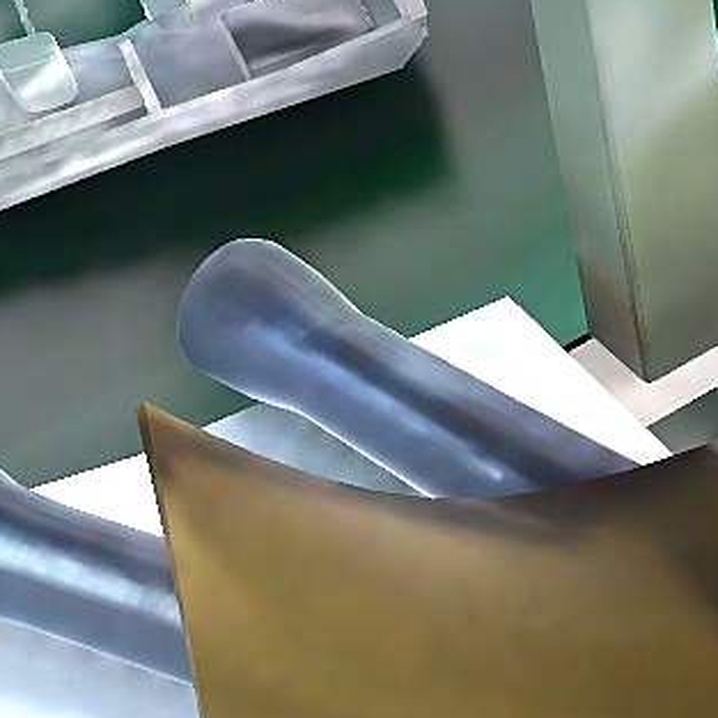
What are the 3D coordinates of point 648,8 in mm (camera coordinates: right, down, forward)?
(99, -120, 1236)

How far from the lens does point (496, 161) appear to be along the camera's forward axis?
149.1cm

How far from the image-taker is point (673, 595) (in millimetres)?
1087

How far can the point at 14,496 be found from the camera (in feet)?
4.001

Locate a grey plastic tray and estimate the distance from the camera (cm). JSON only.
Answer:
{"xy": [297, 8], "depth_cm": 153.2}

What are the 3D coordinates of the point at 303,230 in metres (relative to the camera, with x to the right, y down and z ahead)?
(-0.022, -0.052, 1.480)

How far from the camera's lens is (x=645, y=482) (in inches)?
45.16

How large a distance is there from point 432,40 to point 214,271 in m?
0.306

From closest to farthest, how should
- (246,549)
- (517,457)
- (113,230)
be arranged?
(246,549)
(517,457)
(113,230)

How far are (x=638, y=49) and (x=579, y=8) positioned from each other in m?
0.030

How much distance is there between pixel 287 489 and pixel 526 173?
1.391ft

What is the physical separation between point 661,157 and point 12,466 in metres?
0.296

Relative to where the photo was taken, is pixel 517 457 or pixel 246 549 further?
pixel 517 457

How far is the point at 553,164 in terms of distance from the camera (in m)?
1.484

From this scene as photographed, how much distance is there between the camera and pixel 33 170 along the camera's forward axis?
4.878ft

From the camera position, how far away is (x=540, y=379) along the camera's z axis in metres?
1.292

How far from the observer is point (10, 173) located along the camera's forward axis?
1.486 meters

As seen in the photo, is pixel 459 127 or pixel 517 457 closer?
pixel 517 457
